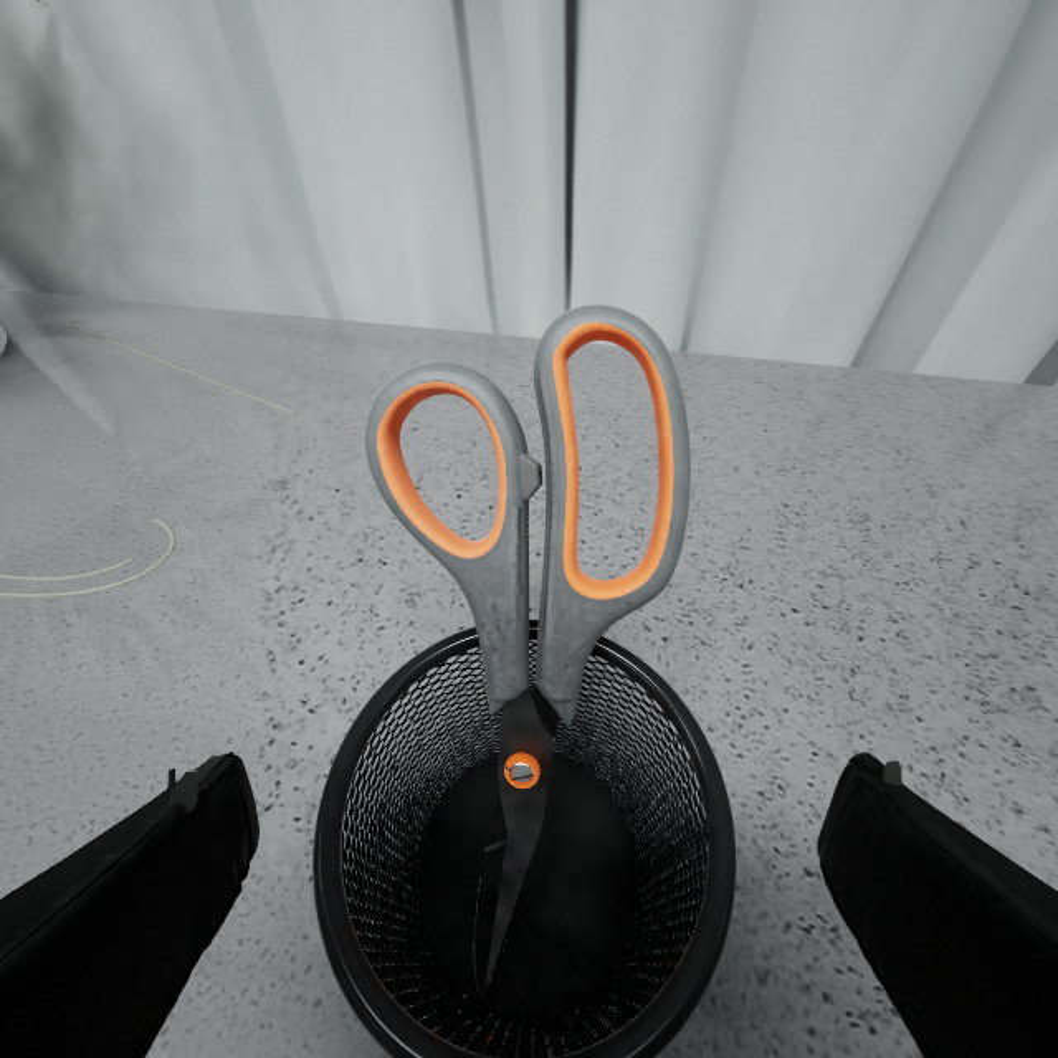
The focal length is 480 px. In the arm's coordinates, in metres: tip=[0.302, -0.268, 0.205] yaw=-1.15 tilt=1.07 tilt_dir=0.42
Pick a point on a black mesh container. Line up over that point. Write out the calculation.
Black mesh container: at (569, 989)
Where the gripper would land: (534, 884)
Error right in the image ≈ 0.011 m
Error up in the image ≈ -0.028 m
Image right, in the arm's axes = (cos(yaw), sin(yaw)) = (cos(-1.15), sin(-1.15)) = (0.408, -0.913)
Image up, in the arm's axes = (-sin(yaw), cos(yaw)) = (0.913, 0.408)
Move = error right · image right + error up · image up = 0.011 · (0.408, -0.913) + (-0.028) · (0.913, 0.408) = (-0.021, -0.021) m
Target = tip + move = (0.302, -0.268) + (-0.021, -0.021) = (0.281, -0.289) m
Distance to move = √((-0.021)² + (-0.021)²) = 0.030 m
Lined up already (within 0.02 m)? 0.030 ≥ 0.02, so no
